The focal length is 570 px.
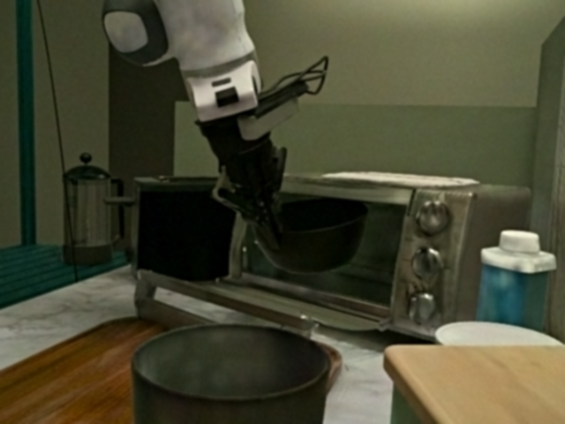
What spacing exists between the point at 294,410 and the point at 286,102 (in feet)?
1.519

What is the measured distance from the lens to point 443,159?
1.152 m

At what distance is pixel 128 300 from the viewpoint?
2.980 feet

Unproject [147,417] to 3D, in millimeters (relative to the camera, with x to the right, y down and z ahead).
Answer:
(-55, 83, 233)

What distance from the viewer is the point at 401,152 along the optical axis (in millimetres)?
1174

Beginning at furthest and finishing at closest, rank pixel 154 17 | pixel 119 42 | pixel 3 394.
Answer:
pixel 119 42, pixel 154 17, pixel 3 394

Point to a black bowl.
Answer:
(337, 239)

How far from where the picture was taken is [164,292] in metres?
0.962

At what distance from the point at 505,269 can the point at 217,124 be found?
349 mm

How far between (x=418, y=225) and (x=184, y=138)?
2.456 feet

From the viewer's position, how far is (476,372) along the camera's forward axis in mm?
295

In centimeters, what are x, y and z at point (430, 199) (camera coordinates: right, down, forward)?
(18.0, -1.6, 69.9)

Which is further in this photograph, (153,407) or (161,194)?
(161,194)

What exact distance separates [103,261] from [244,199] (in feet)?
2.012

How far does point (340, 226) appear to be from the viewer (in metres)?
0.748

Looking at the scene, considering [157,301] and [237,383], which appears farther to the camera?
[157,301]

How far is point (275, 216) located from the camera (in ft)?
2.472

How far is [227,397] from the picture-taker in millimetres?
218

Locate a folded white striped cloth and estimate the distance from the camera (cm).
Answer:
(389, 177), 80.9 cm
